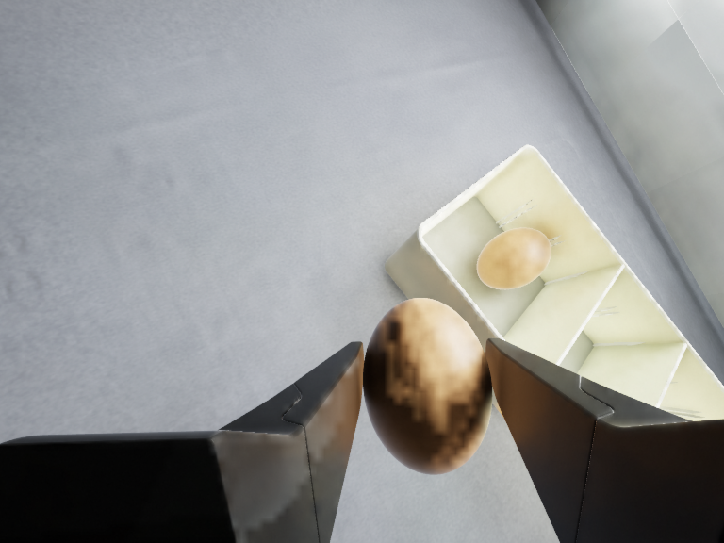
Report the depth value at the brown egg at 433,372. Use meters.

Roughly 0.084 m.

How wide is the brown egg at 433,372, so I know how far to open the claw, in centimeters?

Roughly 4.0 cm.

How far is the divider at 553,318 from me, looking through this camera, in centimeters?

Roughly 21.0 cm.

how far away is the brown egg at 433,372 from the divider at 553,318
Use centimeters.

Roughly 16.1 cm.

